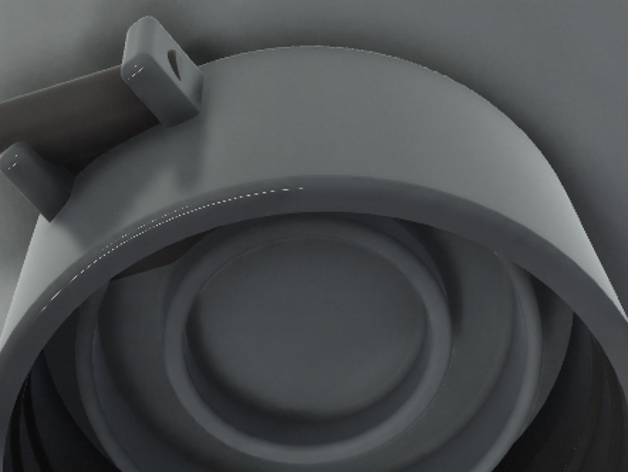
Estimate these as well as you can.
Compared with the point at (479, 287), is the point at (392, 151) farther from the camera? Write 1 for yes and 0 for no.
0
Compared with the point at (175, 314), is the point at (135, 228) farther from the camera? Write 1 for yes and 0 for no.
0
Compared with the point at (348, 385), is the point at (613, 380) farther from the camera? Write 1 for yes and 0 for no.
0
Give me the depth of the point at (422, 111). Give it in centimetres. Round it.
13 cm.
What is the true 3D distance from the point at (613, 380) to the point at (392, 151), in centimetres? Round it.
3 cm.
